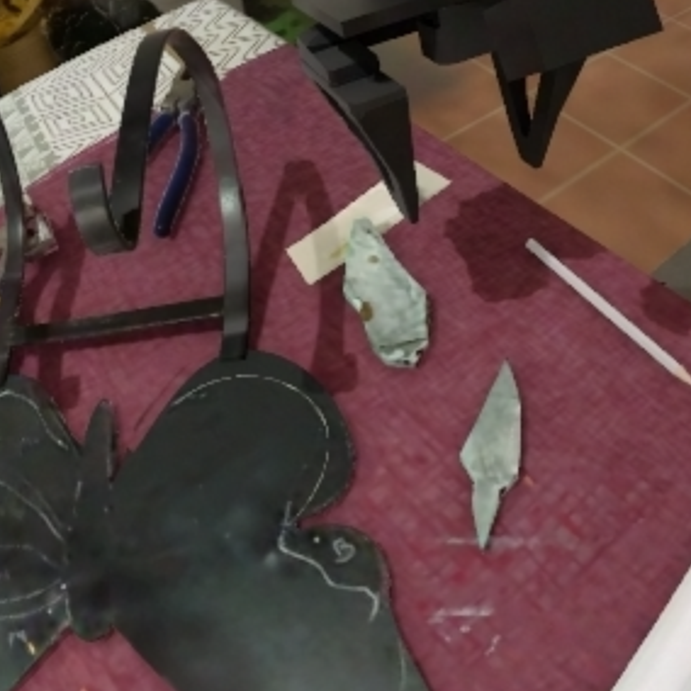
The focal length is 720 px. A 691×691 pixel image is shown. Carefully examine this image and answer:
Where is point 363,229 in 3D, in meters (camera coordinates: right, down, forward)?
(0.010, -0.067, 0.412)

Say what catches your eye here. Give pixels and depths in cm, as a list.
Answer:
- narrow grey glass shard (497, 441): 32.2 cm
- large grey shard (405, 327): 36.9 cm

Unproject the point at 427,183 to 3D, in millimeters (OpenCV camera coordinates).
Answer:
(50, -101, 438)

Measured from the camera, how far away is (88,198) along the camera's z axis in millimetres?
218

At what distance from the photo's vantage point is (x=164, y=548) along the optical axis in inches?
12.62

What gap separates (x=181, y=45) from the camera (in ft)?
1.16

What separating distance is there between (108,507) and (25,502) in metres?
0.05

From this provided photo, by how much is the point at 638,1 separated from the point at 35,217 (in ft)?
1.37

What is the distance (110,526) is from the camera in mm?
330

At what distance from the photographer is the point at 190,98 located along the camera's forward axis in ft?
1.69

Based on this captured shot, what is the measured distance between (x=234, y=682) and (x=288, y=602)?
0.04 meters

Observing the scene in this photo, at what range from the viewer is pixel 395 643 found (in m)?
0.28

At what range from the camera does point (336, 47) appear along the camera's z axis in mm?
262

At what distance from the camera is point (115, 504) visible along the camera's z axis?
33.7 centimetres

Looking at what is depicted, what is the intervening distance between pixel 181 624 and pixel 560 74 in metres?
0.28

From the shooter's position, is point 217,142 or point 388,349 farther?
point 217,142

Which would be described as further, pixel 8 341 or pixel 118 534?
pixel 8 341
